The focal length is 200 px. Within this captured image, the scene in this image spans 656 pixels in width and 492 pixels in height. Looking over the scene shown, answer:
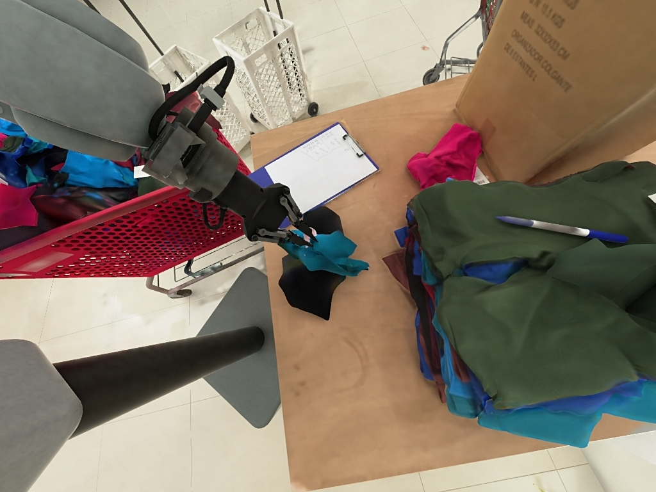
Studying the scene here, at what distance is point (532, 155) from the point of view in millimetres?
436

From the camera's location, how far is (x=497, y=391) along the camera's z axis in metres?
0.265

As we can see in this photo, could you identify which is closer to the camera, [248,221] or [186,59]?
[248,221]

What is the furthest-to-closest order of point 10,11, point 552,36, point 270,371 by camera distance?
point 270,371 → point 552,36 → point 10,11

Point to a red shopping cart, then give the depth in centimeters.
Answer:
(30, 263), 63.4 centimeters

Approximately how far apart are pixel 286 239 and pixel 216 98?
27.6cm

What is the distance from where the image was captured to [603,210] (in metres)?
0.298

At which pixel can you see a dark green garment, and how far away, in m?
(630,264), 0.199 m

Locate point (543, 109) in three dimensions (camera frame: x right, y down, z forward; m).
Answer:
(0.423, -0.267, 0.389)

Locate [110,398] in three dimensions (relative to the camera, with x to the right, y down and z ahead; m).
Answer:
(-0.406, 0.285, 0.371)

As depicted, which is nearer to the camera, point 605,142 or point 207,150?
point 207,150

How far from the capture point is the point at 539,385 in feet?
0.827

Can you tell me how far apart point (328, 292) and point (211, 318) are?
0.903 meters

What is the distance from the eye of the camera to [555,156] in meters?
0.397

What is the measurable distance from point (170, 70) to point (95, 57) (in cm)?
191.8

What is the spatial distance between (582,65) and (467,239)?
0.340m

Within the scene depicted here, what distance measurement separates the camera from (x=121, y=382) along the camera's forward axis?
0.391 m

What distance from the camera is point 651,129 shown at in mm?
392

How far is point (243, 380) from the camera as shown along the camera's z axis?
96.6 centimetres
